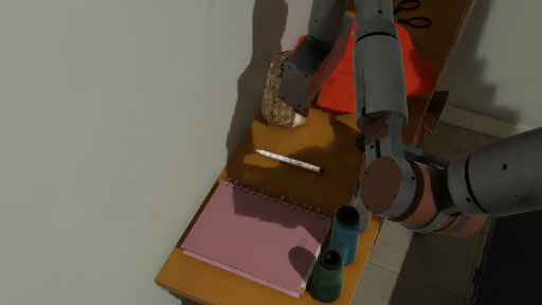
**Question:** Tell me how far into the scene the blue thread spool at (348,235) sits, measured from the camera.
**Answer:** Approx. 0.868 meters

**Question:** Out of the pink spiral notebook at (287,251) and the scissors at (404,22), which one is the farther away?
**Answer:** The scissors

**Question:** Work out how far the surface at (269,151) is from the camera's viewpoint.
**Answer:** Approx. 1.091 meters

